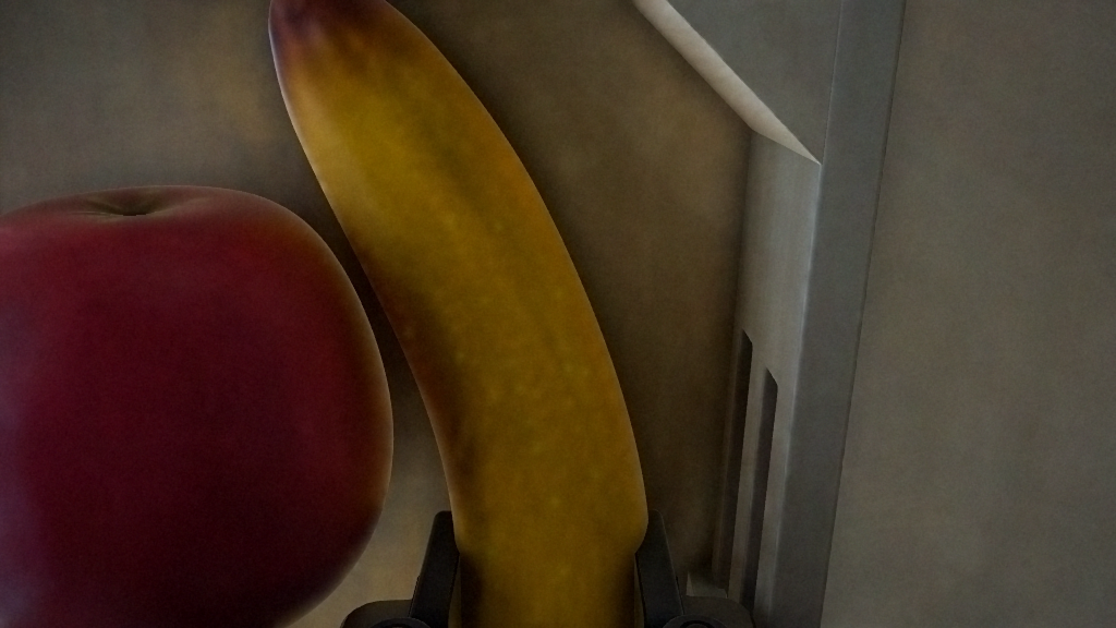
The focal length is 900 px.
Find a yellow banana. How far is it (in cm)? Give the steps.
Location: (518, 352)
Endpoints: (394, 333), (576, 272)
Span in the image = sqrt((576 - 394)^2 + (333 - 272)^2) = 192 px
True span: about 3.3 cm
Distance = focal length * true span / span in the image = 900 * 3.3 / 192 = 15.5 cm
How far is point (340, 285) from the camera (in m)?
0.147
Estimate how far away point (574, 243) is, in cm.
18.0
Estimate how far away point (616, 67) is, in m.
0.169
